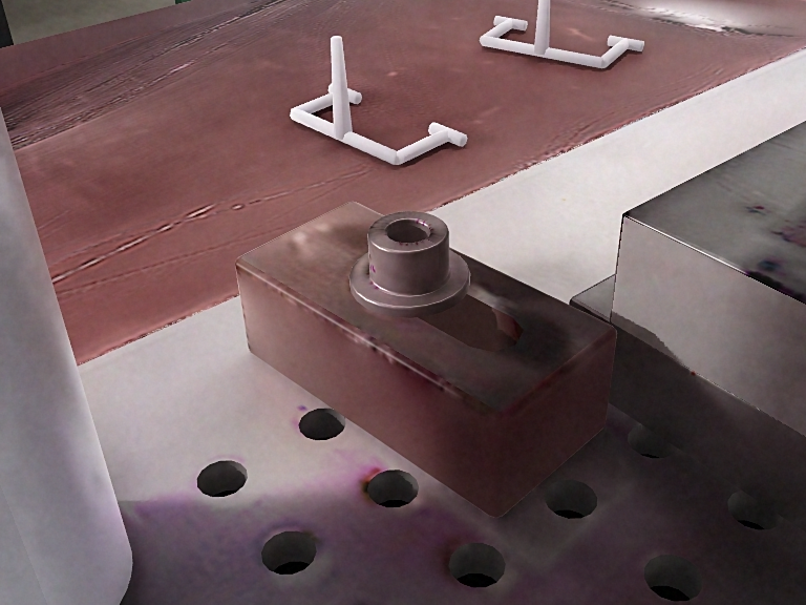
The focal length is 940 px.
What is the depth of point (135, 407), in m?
0.21
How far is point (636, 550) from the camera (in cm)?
17.6
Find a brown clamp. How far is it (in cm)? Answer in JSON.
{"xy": [429, 342], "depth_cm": 18.6}
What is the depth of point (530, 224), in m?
0.27
